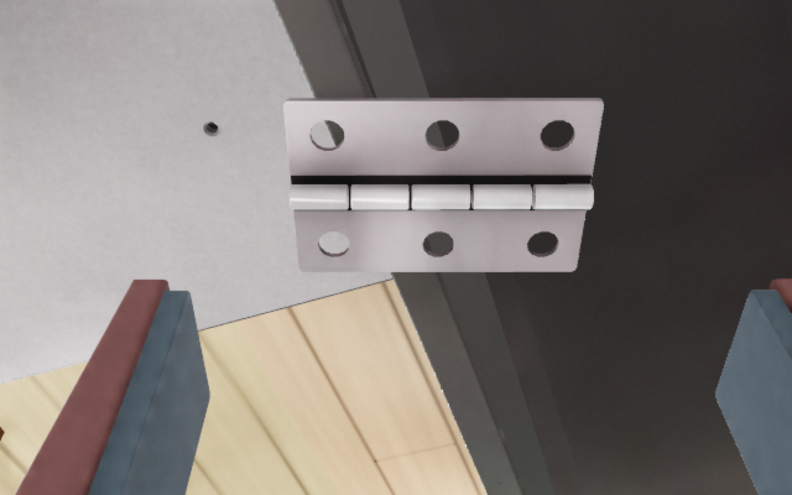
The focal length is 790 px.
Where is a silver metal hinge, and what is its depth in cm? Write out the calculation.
Location: (488, 183)
Edges: (291, 185), (591, 185)
Size in the image = 591 - 291 = 300 px
Real size ~ 4.9 cm
Distance = focal length * real size / size in the image = 790 * 4.9 / 300 = 12.9 cm
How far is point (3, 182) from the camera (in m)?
0.63
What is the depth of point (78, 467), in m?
0.07
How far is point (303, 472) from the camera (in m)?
1.47
